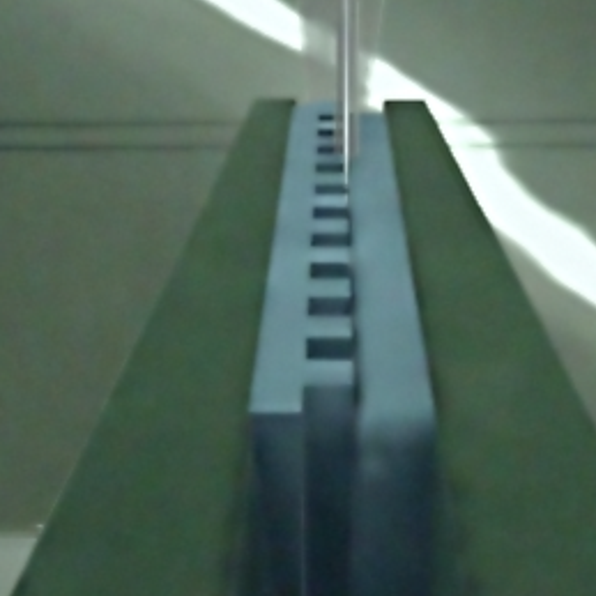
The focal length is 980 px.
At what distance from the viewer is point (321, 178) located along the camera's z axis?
2.42 inches

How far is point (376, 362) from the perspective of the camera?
0.137ft

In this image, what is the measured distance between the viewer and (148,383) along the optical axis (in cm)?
3.9

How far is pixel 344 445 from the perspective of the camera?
0.132ft

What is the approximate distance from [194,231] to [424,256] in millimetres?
13

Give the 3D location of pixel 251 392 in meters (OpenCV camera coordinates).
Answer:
(-0.002, 0.004, 0.039)

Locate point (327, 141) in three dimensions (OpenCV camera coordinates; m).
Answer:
(0.002, -0.011, 0.069)

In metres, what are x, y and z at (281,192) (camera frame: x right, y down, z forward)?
(-0.001, -0.006, 0.059)

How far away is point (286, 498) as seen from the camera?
38mm

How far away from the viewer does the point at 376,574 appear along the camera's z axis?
41 millimetres

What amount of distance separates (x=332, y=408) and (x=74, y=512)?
0.012 metres

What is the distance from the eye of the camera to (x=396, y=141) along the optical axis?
6.8 cm

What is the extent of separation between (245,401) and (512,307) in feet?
0.046

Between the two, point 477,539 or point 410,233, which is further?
point 410,233

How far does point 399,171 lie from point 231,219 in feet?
0.043

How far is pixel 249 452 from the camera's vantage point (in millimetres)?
36

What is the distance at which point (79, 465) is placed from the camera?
34 millimetres
